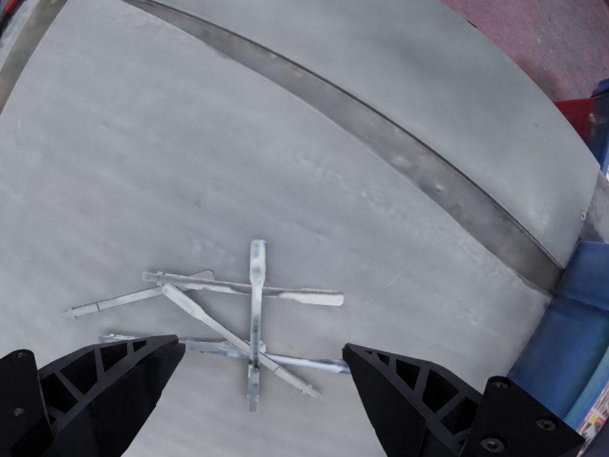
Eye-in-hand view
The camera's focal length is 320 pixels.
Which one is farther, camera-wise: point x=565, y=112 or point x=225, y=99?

Point x=565, y=112.

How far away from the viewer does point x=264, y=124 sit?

Around 150 mm.

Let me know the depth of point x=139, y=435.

Around 159 mm.

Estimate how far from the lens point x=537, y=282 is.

Around 176 mm.

